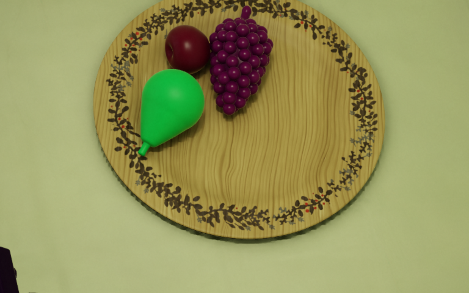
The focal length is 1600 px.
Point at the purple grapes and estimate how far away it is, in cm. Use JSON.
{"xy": [245, 63], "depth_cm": 168.6}
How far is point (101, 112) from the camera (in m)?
1.68
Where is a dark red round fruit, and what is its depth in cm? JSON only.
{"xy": [184, 50], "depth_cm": 169.1}
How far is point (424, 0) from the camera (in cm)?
182.1
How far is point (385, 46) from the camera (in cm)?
178.4
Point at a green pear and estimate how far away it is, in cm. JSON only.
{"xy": [172, 107], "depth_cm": 163.8}
